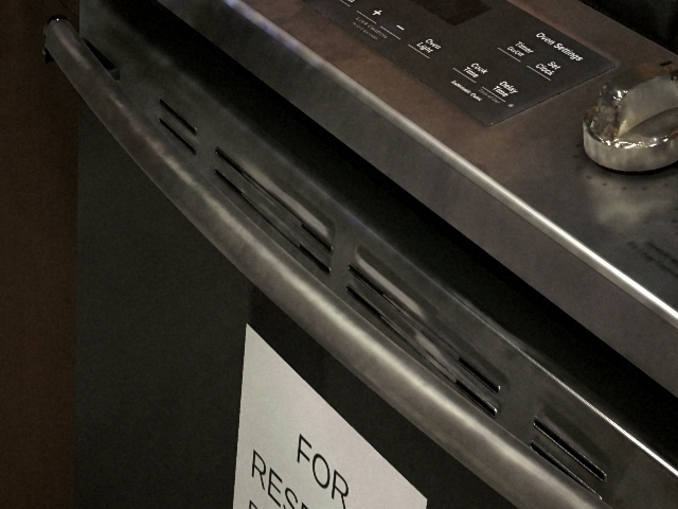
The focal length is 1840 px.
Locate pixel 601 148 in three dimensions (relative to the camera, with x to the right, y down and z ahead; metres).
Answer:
(0.118, -0.047, 0.827)

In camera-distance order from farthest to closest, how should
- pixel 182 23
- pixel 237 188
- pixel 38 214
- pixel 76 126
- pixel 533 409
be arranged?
1. pixel 38 214
2. pixel 76 126
3. pixel 182 23
4. pixel 237 188
5. pixel 533 409

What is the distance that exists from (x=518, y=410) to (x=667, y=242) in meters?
0.160

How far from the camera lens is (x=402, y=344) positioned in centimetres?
99.4

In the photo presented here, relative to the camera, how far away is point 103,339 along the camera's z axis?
54.43 inches

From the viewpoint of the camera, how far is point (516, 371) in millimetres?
906

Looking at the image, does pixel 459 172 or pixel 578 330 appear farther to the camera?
pixel 578 330

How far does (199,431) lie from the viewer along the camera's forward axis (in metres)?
1.250

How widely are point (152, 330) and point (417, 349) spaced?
35.7 cm

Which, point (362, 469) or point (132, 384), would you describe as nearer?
point (362, 469)

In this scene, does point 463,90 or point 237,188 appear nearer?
point 463,90

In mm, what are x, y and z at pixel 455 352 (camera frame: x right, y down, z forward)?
(60, 51, 950)

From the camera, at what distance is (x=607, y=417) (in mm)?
854

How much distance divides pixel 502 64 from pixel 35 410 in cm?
95.9

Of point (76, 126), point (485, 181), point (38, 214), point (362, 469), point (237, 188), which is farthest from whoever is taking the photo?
point (38, 214)

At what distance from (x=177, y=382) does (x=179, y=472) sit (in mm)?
70

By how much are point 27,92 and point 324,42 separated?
0.729 meters

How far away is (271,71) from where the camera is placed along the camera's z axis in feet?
3.268

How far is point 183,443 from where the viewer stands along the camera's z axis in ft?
4.193

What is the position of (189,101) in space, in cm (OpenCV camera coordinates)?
(-9.5, -9.7, 117.0)

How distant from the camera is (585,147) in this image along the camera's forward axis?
2.763 ft

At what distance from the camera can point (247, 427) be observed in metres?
1.181

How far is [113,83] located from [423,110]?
0.348 m
